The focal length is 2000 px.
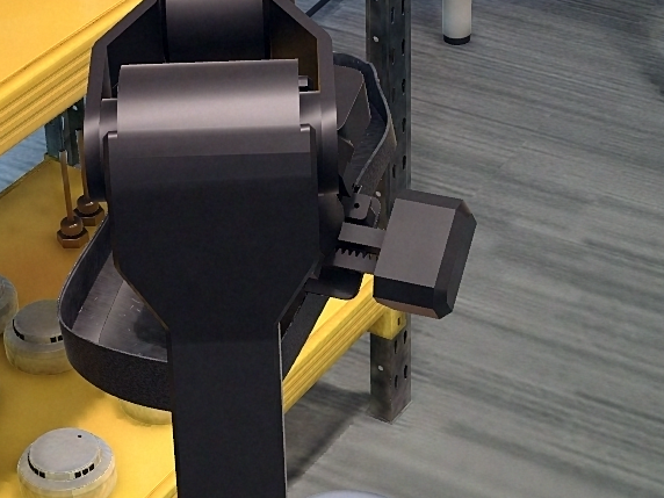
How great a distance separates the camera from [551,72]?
310.1 cm

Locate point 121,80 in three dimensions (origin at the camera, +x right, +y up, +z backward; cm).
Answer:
(-6.9, 5.5, -65.3)

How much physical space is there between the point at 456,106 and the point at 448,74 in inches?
3.77

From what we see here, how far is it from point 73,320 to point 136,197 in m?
0.508

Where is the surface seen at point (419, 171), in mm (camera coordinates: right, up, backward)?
(126, 112, -2877)

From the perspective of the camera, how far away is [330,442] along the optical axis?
2.387 m

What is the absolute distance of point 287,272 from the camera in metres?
0.667

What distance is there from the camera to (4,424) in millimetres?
2079

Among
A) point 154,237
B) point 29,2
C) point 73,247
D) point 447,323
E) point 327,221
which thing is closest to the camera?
point 154,237

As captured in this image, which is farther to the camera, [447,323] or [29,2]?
[447,323]

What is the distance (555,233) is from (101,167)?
2.117m

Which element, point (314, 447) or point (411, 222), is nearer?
point (411, 222)

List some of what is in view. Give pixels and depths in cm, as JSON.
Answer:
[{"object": "bolt", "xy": [73, 237], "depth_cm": 233.9}]

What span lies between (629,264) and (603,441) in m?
0.372

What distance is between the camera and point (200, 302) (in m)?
0.674

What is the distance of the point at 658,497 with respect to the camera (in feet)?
7.526

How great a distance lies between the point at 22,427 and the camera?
2.073 m

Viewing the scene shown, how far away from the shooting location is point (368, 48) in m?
2.139
